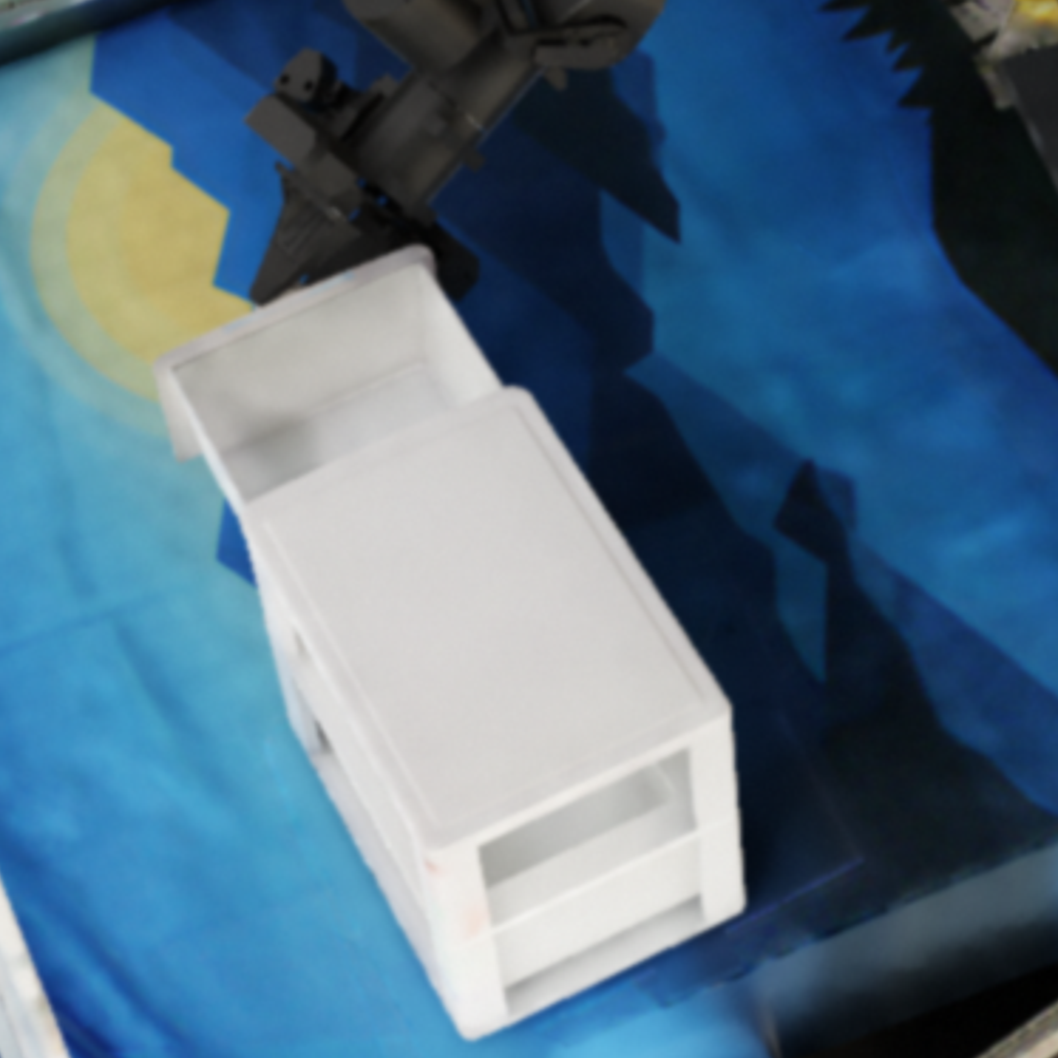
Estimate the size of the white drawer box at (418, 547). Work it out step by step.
Physical span: about 40.9 cm
Edge pixels: (281, 295), (643, 959)
Span in pixels = sqrt((643 - 281)^2 + (959 - 295)^2) = 756 px
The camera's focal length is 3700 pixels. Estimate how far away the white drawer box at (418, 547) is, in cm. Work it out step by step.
Depth = focal length * physical span / span in pixels = 3700 * 40.9 / 756 = 200.2 cm
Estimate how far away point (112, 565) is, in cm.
217.1
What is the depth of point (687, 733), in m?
1.826
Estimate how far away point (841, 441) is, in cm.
216.7
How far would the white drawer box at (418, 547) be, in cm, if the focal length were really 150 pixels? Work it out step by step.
Depth = focal length * physical span / span in pixels = 150 * 40.9 / 756 = 8.1 cm
